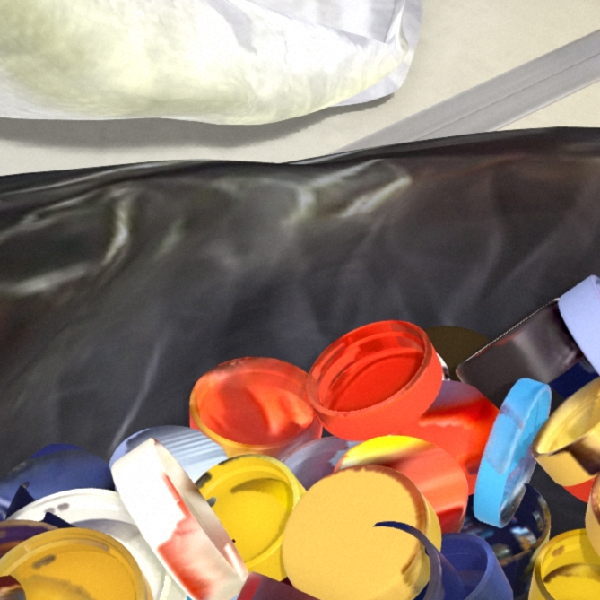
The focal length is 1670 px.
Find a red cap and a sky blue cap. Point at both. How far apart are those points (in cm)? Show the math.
Red cap: at (361, 382), depth ~ 34.4 cm
Sky blue cap: at (492, 485), depth ~ 31.3 cm
Difference across the image ~ 3.0 cm
Depth difference = 34.4 - 31.3 = 3.1 cm
Total distance = sqrt(difference across the image**2 + depth difference**2) = sqrt(3.0**2 + 3.1**2) = 4.3 cm
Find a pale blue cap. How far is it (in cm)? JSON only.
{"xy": [578, 312], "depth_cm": 33.2}
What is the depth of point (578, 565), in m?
0.320
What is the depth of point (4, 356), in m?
0.297
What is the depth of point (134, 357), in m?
0.334
